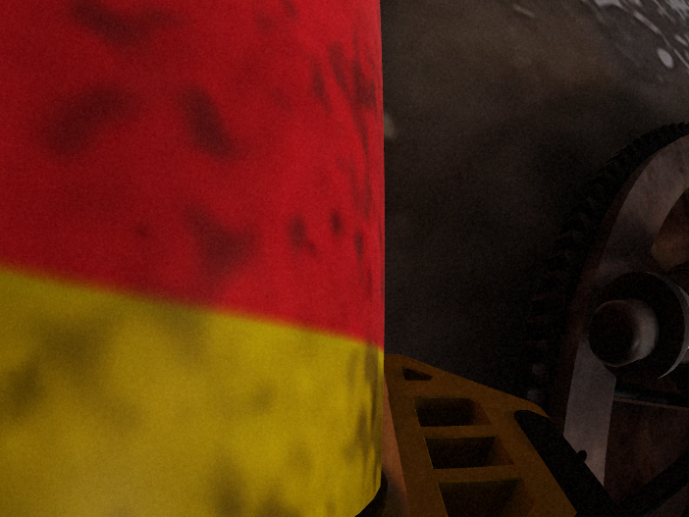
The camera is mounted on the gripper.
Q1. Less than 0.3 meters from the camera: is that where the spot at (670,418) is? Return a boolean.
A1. true

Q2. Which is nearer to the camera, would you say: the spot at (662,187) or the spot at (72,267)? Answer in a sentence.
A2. Of the spot at (662,187) and the spot at (72,267), the camera is closer to the spot at (72,267).

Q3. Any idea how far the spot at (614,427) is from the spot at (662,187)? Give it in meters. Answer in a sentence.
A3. The spot at (614,427) and the spot at (662,187) are 0.104 meters apart.

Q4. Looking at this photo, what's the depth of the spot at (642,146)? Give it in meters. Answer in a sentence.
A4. In camera coordinates, the spot at (642,146) has a depth of 0.172 meters.

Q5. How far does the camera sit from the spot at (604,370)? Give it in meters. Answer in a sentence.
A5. From the viewpoint of this photo, the spot at (604,370) is 0.135 meters away.

